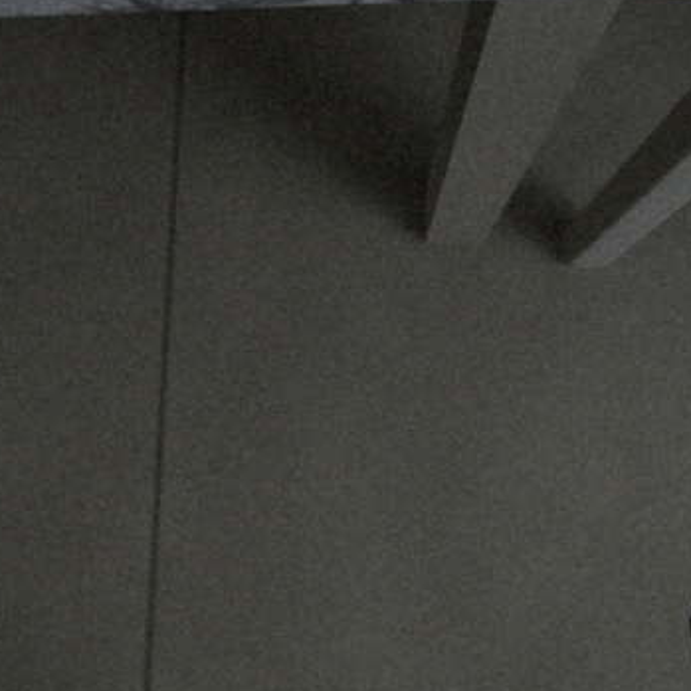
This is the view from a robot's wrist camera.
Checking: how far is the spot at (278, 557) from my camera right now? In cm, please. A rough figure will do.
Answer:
86 centimetres
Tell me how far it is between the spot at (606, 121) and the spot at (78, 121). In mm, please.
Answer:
469 millimetres
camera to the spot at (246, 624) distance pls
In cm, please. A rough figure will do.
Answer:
85 centimetres
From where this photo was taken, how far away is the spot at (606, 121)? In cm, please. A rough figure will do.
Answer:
90 centimetres
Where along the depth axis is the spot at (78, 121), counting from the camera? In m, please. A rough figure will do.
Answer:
0.90 metres
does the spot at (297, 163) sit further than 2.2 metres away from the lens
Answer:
no
